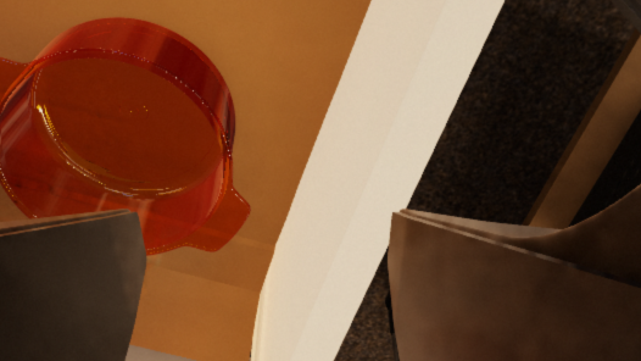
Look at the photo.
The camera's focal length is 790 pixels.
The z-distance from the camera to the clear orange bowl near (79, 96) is 30.2 centimeters.
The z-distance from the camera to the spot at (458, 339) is 7.8 centimeters.
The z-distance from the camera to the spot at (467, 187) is 83.5 centimeters.
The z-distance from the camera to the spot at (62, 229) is 8.8 centimeters.
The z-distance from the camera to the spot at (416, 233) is 9.9 centimeters.
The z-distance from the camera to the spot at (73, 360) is 9.4 centimeters.
